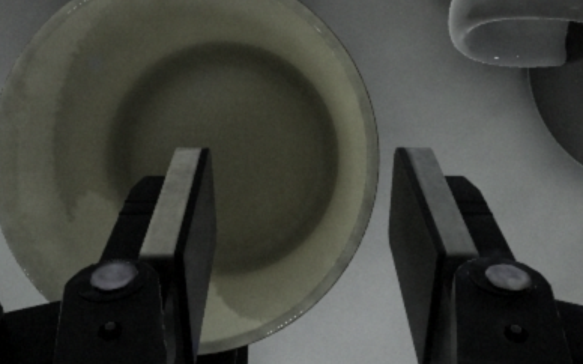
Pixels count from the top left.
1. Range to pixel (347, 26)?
9.4 inches
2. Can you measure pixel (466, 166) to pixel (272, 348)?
3.8 inches
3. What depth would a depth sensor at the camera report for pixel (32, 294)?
9.6 inches
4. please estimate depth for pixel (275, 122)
9.0 inches
